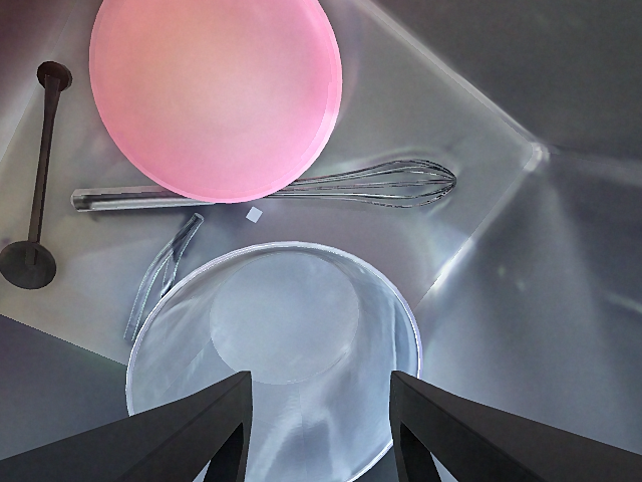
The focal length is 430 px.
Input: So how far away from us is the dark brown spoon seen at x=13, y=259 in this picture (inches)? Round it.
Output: I'd estimate 15 inches.
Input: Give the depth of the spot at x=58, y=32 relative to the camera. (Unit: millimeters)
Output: Looks like 340 millimeters.
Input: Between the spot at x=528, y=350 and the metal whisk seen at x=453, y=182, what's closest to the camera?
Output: The spot at x=528, y=350 is closer.
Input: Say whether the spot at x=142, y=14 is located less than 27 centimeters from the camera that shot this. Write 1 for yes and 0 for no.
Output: 0
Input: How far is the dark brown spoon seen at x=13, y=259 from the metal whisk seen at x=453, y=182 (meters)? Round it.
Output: Somewhere around 0.42 meters.
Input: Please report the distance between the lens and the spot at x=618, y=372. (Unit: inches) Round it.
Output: 11 inches.
